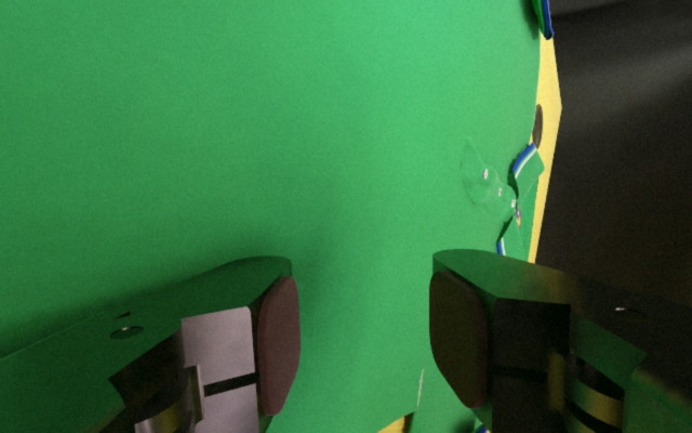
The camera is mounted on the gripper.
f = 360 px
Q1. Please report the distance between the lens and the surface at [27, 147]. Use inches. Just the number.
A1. 3

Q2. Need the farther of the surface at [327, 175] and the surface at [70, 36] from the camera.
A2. surface at [327, 175]

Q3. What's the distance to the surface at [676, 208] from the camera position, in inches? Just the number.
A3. 22

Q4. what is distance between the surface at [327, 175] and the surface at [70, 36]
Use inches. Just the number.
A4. 4

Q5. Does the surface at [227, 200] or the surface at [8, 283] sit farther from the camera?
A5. surface at [227, 200]

